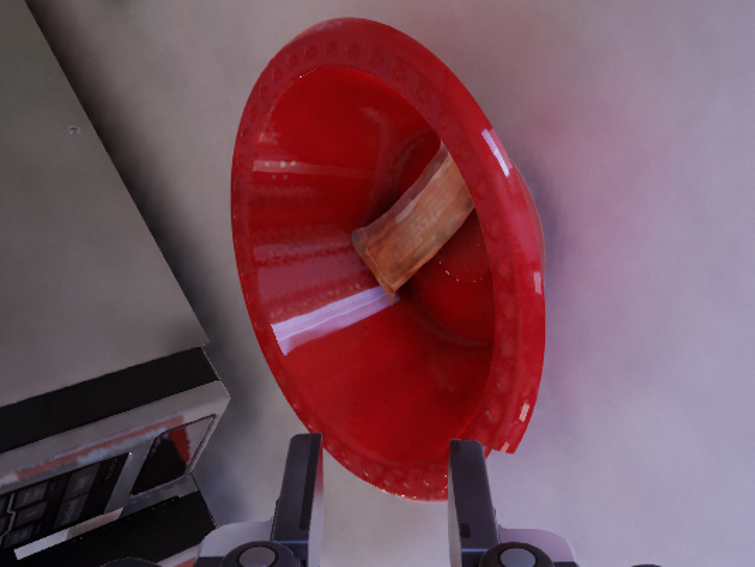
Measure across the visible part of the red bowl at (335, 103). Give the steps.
Physical span ≈ 14.1 cm
Opposite edges: (269, 62), (503, 452)
Span in the image = √((503 − 269)² + (452 − 62)²) = 455 px
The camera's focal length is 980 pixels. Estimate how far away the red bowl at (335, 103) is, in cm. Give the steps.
Depth = focal length × physical span ÷ span in the image = 980 × 14.1 ÷ 455 = 30.4 cm
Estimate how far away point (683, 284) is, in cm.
26.7
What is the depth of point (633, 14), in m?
0.263
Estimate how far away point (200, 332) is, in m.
0.448
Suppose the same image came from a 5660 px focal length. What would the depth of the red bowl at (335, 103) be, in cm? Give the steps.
Depth = focal length × physical span ÷ span in the image = 5660 × 14.1 ÷ 455 = 175.4 cm
